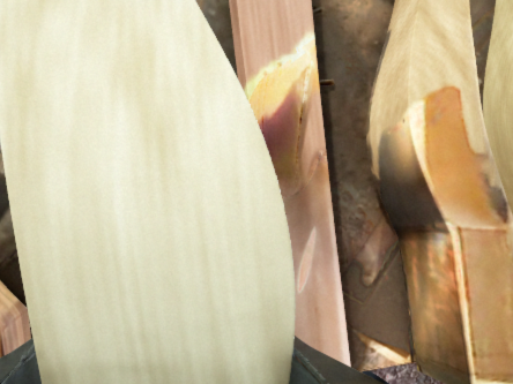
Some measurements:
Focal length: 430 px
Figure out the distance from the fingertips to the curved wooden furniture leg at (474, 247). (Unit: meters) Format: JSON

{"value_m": 0.224}

